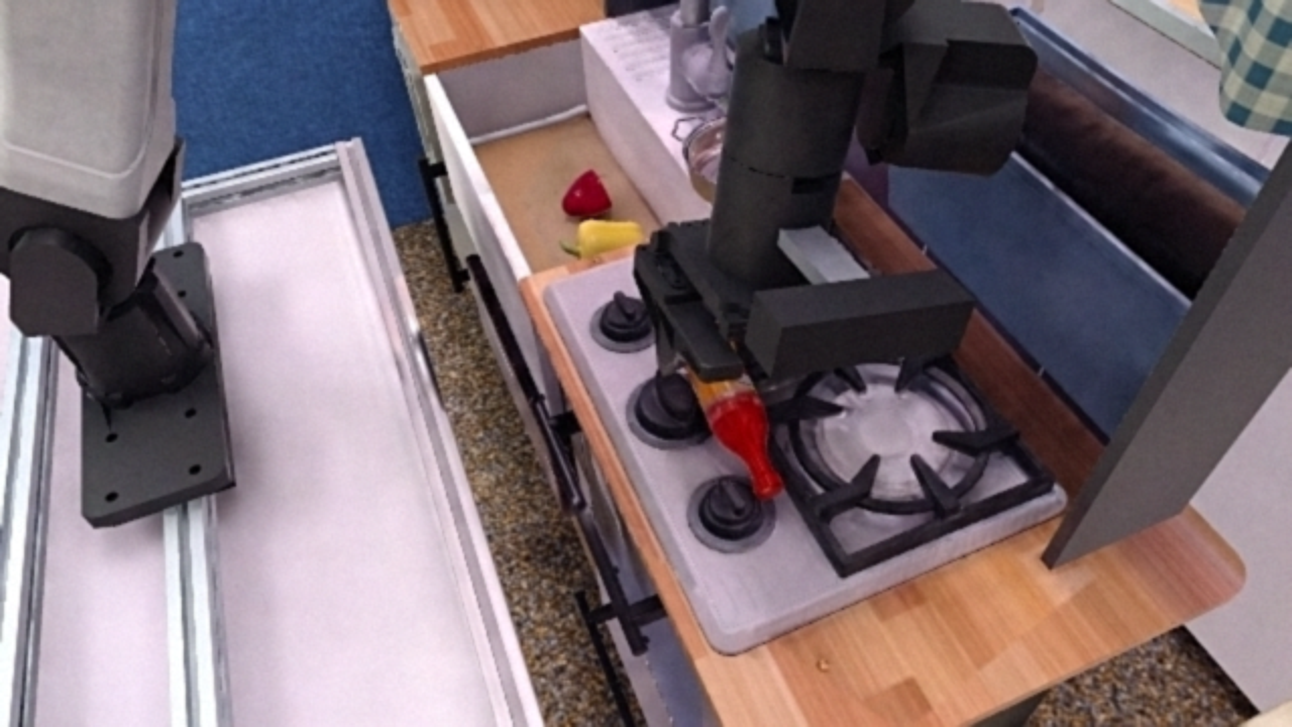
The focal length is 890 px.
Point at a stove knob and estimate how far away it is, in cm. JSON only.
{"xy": [725, 509], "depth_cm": 47.5}
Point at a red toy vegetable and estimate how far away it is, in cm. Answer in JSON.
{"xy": [584, 196], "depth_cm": 81.0}
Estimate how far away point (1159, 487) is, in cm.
44.5
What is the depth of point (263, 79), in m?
1.217
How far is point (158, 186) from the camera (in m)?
0.431
